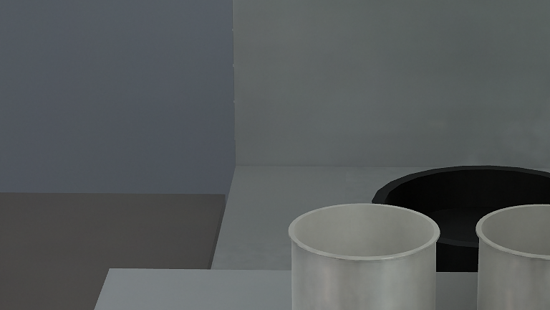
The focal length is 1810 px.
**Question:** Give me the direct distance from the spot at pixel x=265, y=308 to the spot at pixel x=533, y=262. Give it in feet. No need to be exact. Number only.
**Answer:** 1

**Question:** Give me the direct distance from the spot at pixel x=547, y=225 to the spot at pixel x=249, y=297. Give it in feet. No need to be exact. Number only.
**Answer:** 1

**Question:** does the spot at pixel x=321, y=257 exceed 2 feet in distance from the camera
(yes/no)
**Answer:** yes

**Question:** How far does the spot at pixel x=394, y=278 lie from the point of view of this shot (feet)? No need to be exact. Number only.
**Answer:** 4

